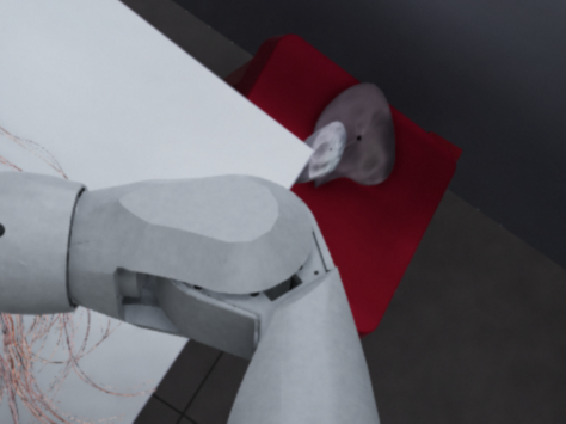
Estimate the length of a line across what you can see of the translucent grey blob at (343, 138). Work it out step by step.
Actual span ≈ 10.9 cm
Edges: (341, 92), (345, 176)
Span in the image = √((345 - 341)² + (176 - 92)²) = 84 px
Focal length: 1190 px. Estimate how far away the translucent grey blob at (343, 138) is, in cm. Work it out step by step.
Distance from the camera = focal length × actual span / span in the image = 1190 × 10.9 / 84 = 154.4 cm
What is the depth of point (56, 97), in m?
1.202
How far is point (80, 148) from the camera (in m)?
1.198
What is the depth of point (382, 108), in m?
1.522
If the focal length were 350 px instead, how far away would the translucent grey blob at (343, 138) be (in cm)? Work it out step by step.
Distance from the camera = focal length × actual span / span in the image = 350 × 10.9 / 84 = 45.4 cm
